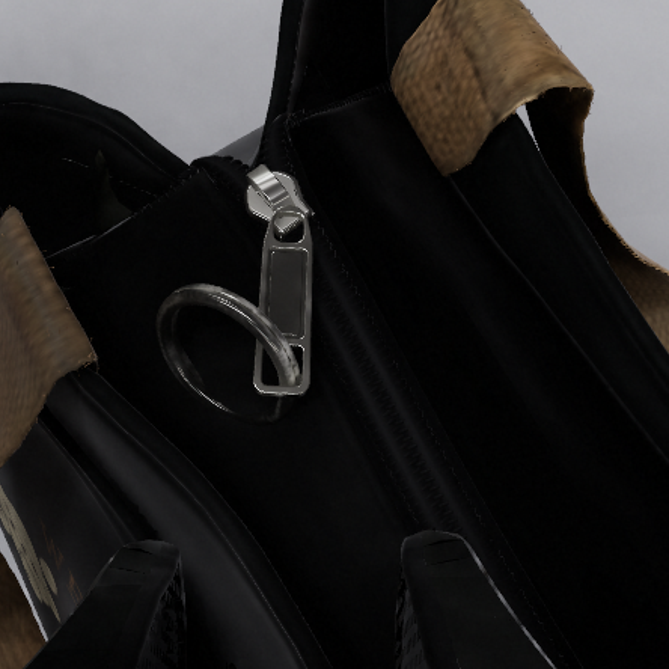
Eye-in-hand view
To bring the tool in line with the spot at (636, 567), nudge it right.
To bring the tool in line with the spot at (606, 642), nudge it right.
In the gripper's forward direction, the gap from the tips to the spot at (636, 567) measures two inches.
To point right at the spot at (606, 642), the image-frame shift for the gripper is down.
